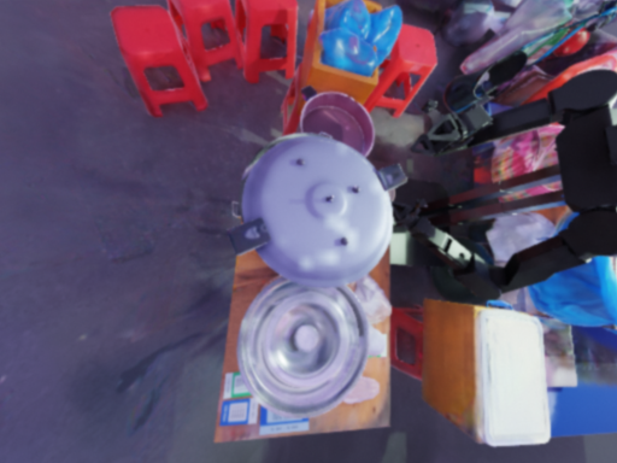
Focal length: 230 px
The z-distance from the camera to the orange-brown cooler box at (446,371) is 108.1 centimeters.
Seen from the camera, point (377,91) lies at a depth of 166.4 centimeters.
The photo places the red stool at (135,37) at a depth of 109.9 centimeters.
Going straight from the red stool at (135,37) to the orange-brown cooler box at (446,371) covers 220.8 centimeters.
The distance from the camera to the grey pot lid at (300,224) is 46.1 centimeters.
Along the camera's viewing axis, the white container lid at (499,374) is 95.1 centimeters out.
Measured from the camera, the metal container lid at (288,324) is 57.3 centimeters away.
